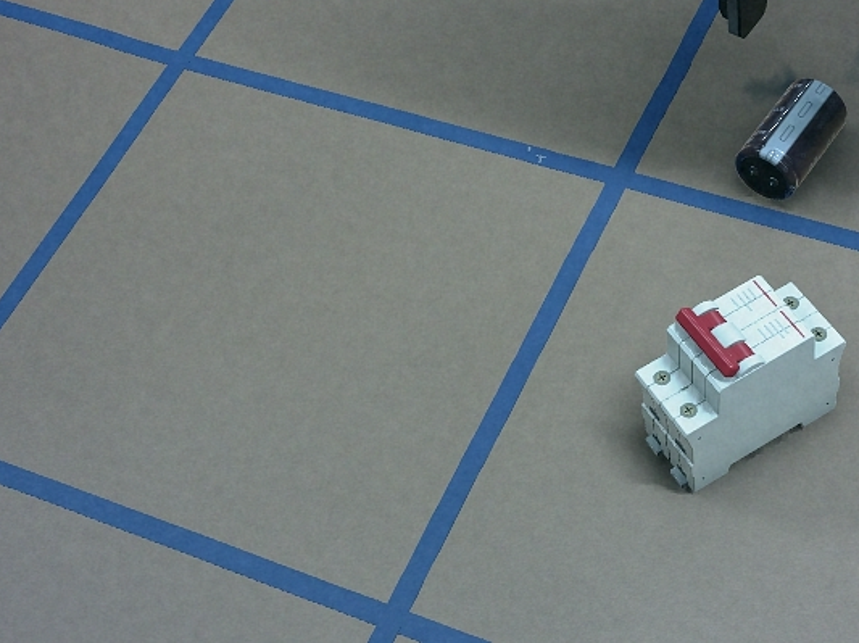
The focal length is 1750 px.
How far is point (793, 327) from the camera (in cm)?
67.5
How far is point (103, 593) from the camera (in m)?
0.72
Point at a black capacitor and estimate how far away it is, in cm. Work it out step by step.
Location: (774, 145)
Opposite edges: (752, 189), (831, 87)
Apparent span = sqrt((831 - 752)^2 + (189 - 87)^2) = 129 px
Physical span ≈ 5.8 cm
Distance from the camera = focal length * physical span / apparent span = 1750 * 5.8 / 129 = 78.7 cm
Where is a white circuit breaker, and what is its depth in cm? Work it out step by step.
Location: (716, 348)
Opposite edges: (646, 425), (824, 318)
Apparent span = sqrt((824 - 646)^2 + (425 - 318)^2) = 208 px
Physical span ≈ 8.4 cm
Distance from the camera = focal length * physical span / apparent span = 1750 * 8.4 / 208 = 70.7 cm
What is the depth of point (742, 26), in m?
0.76
